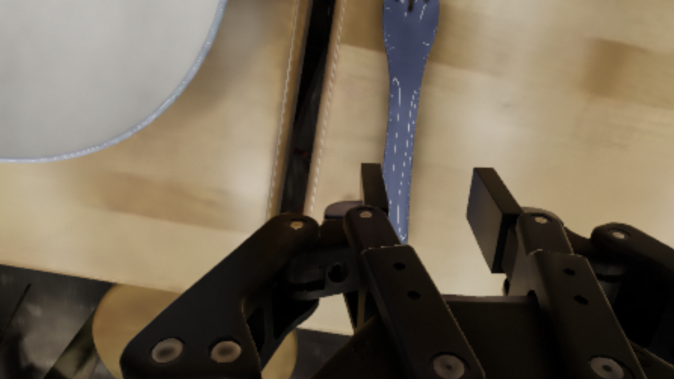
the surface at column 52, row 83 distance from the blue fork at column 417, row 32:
15.8 cm
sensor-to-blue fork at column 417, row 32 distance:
21.3 cm
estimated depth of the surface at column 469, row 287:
28.2 cm
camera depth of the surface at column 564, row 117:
23.3 cm
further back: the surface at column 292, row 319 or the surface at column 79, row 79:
the surface at column 79, row 79
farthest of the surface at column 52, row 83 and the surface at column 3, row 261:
the surface at column 3, row 261
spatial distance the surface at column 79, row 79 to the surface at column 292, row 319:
14.1 cm
